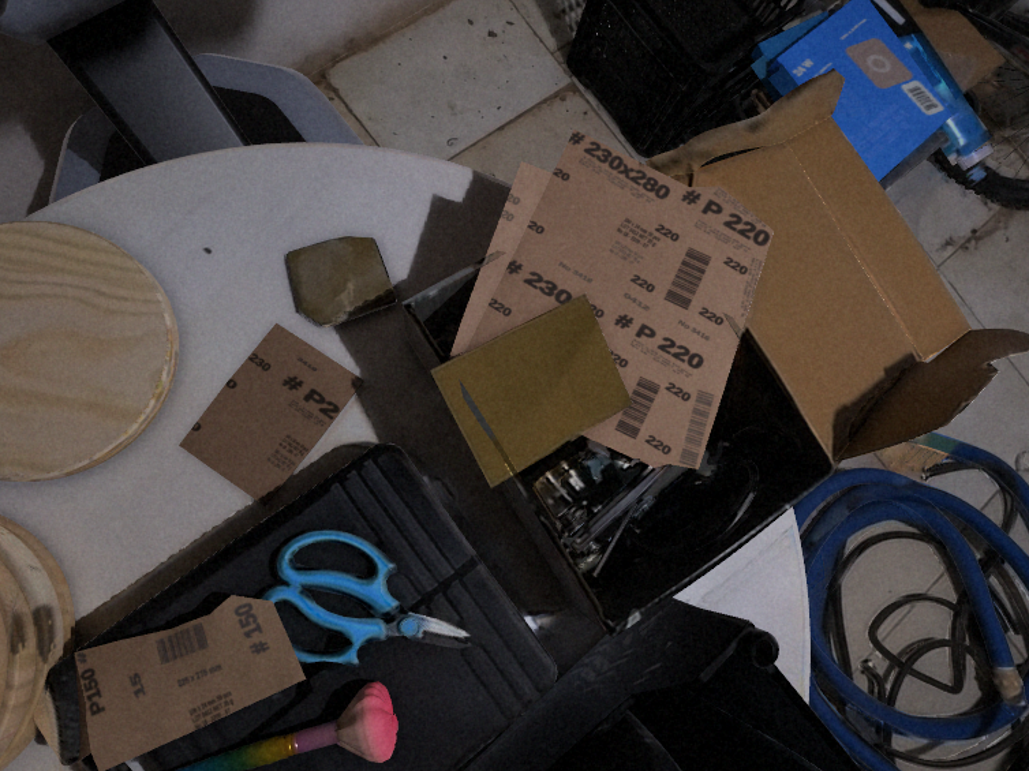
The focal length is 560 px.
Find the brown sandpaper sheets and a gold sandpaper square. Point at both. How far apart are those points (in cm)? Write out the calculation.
Brown sandpaper sheets: pixel (572, 244), depth: about 42.5 cm
Gold sandpaper square: pixel (572, 377), depth: about 41.8 cm
Offset in the image plane: about 10.0 cm
Depth offset = 42.5 - 41.8 = 0.7 cm
Total distance = sqrt(offset in the image plane^2 + depth offset^2) = sqrt(10.0^2 + 0.7^2) = 10.0 cm
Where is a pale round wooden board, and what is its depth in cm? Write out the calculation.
Position in the image: (77, 319)
Edge pixels: (25, 221), (25, 481)
Size in the image = 481 - 221 = 260 px
Physical size: about 20.4 cm
Distance from the camera = focal length * physical size / size in the image = 560 * 20.4 / 260 = 43.9 cm
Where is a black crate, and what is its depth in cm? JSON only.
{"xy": [683, 32], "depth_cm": 140.3}
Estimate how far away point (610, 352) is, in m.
0.422
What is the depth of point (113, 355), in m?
0.437
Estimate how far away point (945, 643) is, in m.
1.263
